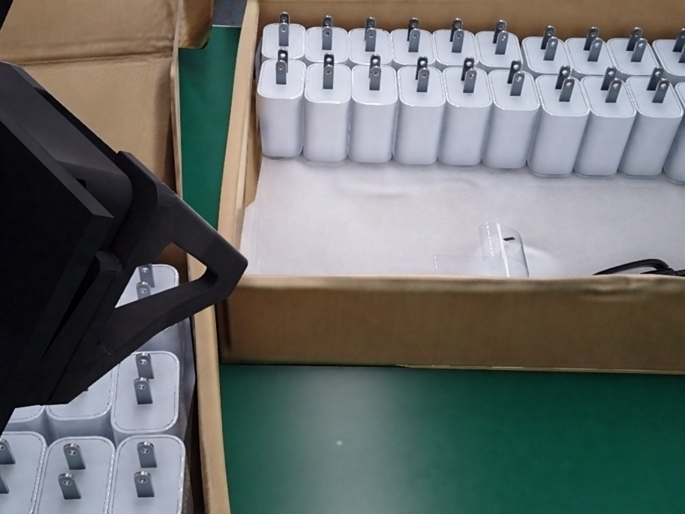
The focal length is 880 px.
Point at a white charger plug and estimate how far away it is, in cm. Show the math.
Location: (560, 121)
Endpoints: (554, 174), (565, 65)
Apparent size = √((565 − 554)² + (174 − 65)²) = 110 px
Actual size ≈ 6.3 cm
Depth = focal length × actual size / apparent size = 880 × 6.3 / 110 = 50.4 cm
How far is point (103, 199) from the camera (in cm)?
20.5
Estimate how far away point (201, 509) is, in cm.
37.3
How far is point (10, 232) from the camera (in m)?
0.195
